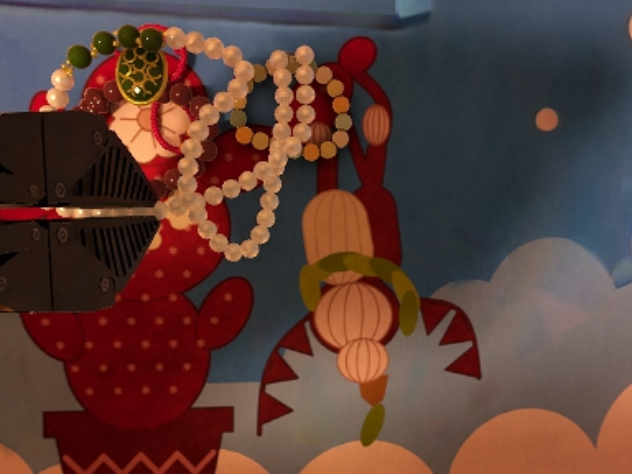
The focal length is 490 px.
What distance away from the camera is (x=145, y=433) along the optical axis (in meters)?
0.272

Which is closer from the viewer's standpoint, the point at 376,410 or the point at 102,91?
the point at 102,91

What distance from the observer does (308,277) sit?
0.277 metres

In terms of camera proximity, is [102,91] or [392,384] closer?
[102,91]

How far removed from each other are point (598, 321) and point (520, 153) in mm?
113

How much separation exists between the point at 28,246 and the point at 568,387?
0.301 meters

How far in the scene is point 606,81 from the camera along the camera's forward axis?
0.290 m

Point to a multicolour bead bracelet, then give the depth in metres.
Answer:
(308, 150), 0.264 metres

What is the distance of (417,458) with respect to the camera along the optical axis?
29.0cm

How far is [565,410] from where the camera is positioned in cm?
29.9

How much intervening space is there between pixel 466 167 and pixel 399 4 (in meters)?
0.099

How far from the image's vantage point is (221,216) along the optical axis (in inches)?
10.62

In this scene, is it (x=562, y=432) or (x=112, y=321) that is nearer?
(x=112, y=321)

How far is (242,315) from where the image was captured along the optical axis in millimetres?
274

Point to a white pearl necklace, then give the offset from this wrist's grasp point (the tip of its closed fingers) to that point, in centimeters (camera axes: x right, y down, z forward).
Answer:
[147, 81], offset (1.4, -4.9, -1.8)

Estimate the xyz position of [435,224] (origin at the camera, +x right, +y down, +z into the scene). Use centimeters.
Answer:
(6.9, -0.7, 28.3)

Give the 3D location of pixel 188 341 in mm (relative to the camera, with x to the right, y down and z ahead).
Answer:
(-71, 58, 272)

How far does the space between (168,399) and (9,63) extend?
7.81 inches

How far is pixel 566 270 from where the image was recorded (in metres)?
0.294
